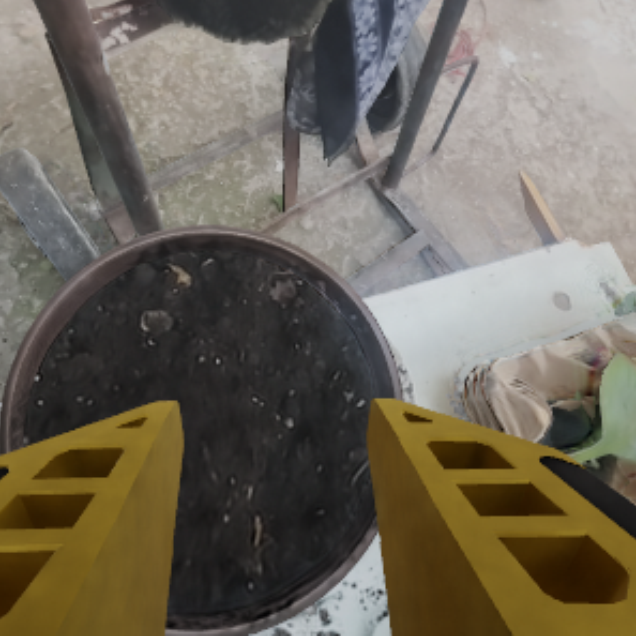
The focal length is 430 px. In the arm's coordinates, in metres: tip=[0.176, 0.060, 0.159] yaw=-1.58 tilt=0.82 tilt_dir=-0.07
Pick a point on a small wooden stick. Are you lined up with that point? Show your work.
Small wooden stick: pixel (549, 236)
Going straight down, the gripper lands at: (258, 418)
Offset right in the picture ≈ 0.246 m
Offset up in the picture ≈ 0.144 m
Picture right, in the arm's axes = (cos(yaw), sin(yaw)) = (cos(-1.58), sin(-1.58)) = (-0.009, -1.000)
Picture up, in the arm's axes = (-sin(yaw), cos(yaw)) = (1.000, -0.009)
Move = offset right × picture right + offset up × picture up = 0.246 × (-0.009, -1.000) + 0.144 × (1.000, -0.009) = (0.142, -0.247) m
Target = tip + move = (0.176, 0.060) + (0.142, -0.247) = (0.318, -0.187) m
Length of the move = √(0.142² + (-0.247)²) = 0.285 m
Lined up (within 0.02 m)? 0.285 ≥ 0.02, so no
